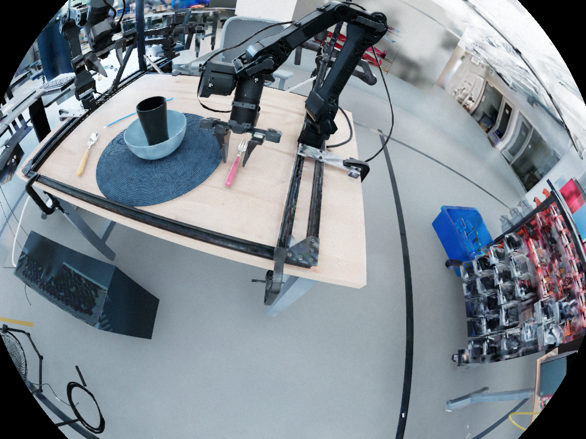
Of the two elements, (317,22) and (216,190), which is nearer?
(317,22)

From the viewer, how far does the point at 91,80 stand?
419 mm

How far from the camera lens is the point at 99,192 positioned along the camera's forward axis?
37.2 centimetres

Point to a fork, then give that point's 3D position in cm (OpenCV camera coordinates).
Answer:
(233, 167), at (-13.9, -12.3, 48.4)

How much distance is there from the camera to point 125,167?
422 millimetres

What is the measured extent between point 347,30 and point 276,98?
454 mm

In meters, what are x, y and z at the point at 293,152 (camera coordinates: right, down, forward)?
(0.001, -0.188, 0.585)

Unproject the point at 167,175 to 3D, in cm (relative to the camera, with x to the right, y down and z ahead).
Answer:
(-29.2, -10.2, 44.1)

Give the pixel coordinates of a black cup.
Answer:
(157, 124)

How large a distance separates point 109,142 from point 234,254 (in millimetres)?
539

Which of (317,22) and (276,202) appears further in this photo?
(276,202)

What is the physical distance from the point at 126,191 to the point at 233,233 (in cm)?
28.2

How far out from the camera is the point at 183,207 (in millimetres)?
414

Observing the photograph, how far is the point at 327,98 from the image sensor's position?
1.487 ft

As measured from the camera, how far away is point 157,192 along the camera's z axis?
0.41 metres

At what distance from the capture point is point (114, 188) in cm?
38.4

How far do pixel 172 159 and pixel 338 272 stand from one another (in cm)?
47.0

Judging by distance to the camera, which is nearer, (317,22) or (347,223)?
(317,22)

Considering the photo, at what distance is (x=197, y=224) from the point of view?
0.40m
